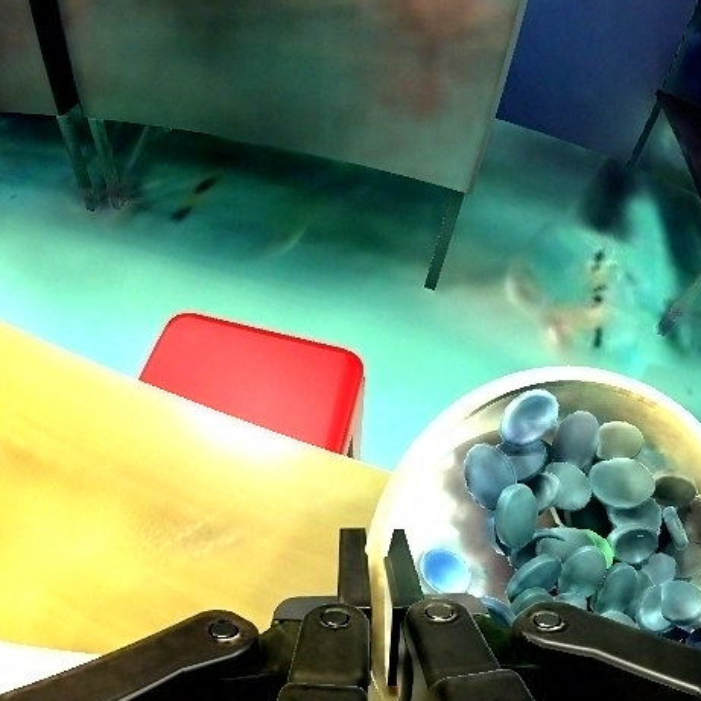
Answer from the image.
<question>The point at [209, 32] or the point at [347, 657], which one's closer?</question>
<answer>That would be the point at [347, 657].</answer>
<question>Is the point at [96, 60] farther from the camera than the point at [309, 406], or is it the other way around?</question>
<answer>The point at [96, 60] is deeper.</answer>
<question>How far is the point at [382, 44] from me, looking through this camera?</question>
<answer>That's 82.7 centimeters.</answer>
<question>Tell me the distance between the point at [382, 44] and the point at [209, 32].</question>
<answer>They're about 37.6 centimeters apart.</answer>
